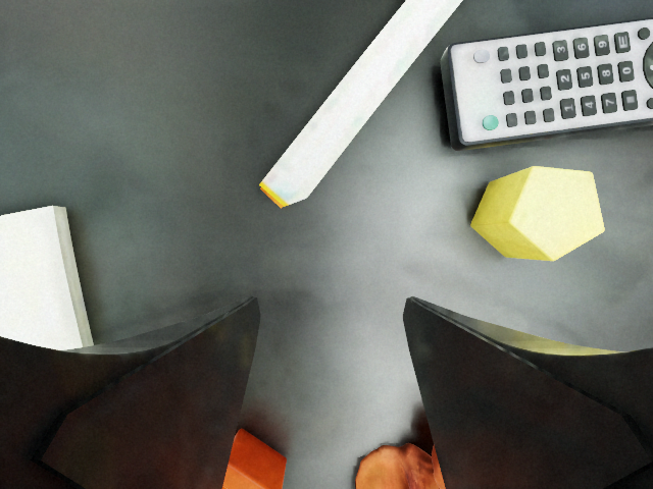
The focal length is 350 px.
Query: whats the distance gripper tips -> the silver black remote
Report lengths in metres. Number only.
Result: 0.148
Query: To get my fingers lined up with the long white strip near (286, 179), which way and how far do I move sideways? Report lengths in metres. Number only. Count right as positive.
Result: -0.023
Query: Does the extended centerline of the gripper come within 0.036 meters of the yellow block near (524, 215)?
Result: no
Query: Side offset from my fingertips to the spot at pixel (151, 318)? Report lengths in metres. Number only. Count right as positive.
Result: -0.094
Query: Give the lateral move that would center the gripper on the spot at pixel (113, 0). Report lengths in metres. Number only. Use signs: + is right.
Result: -0.113
